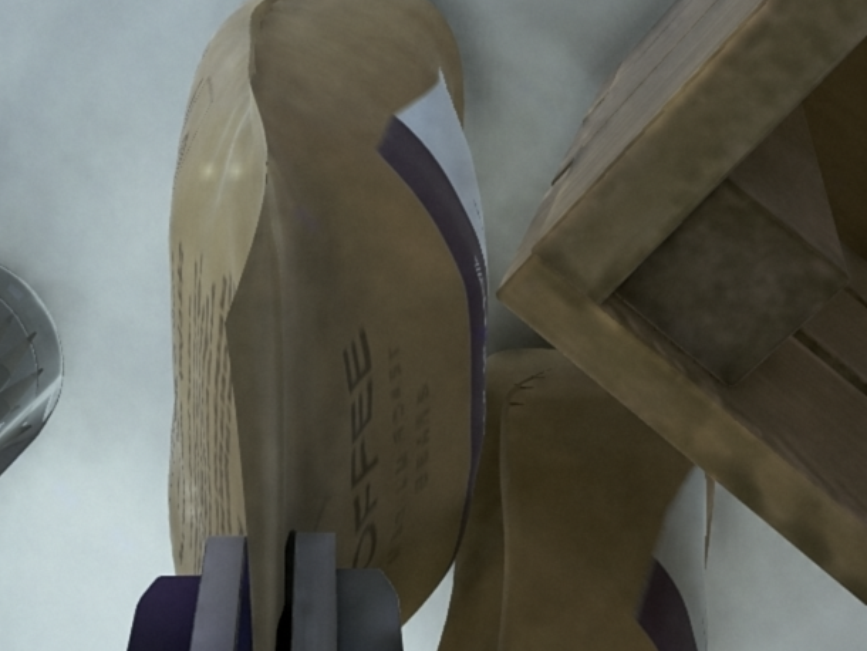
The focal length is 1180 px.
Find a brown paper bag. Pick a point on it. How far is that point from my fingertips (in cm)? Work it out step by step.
Where the fingertips would meet: at (273, 592), depth ≈ 14.6 cm
Brown paper bag: at (311, 286), depth ≈ 15.2 cm
Ahead = object depth - fingertip depth = 15.2 - 14.6 = 0.6 cm
Right of the fingertips ≈ 0.5 cm
Down from the fingertips ≈ -3.7 cm
Straight-line distance = √(ahead² + right² + down²) = √(0.6² + 0.5² + (-3.7)²) = 3.8 cm
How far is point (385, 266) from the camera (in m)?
0.175
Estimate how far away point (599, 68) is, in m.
0.280
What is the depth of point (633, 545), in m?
0.225
